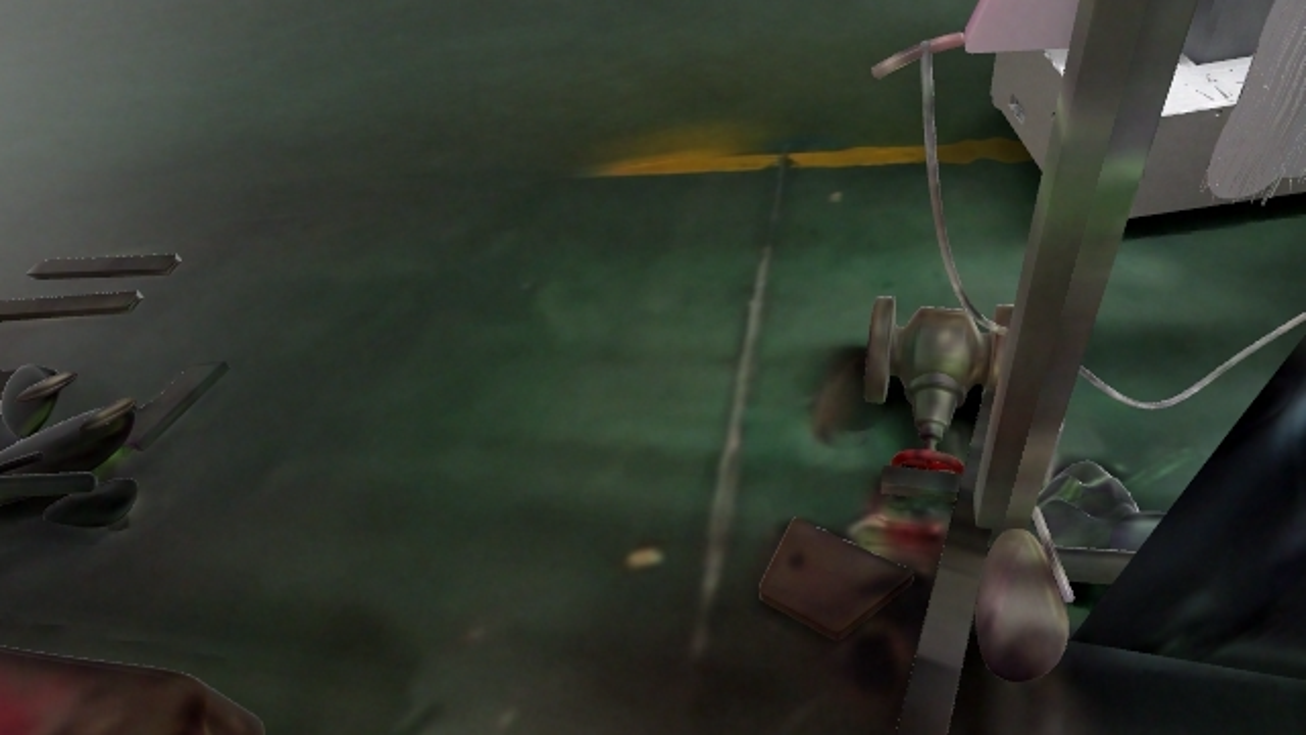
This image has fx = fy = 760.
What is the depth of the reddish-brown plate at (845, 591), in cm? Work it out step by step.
Real size ≈ 14.3 cm
Edges: (773, 555), (879, 608)
Apparent size = √((879 - 773)² + (608 - 555)²) = 119 px
Depth = focal length · real size / apparent size = 760 · 14.3 / 119 = 91.3 cm
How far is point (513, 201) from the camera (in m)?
1.745
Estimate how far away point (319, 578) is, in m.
1.130
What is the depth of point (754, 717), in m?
0.885
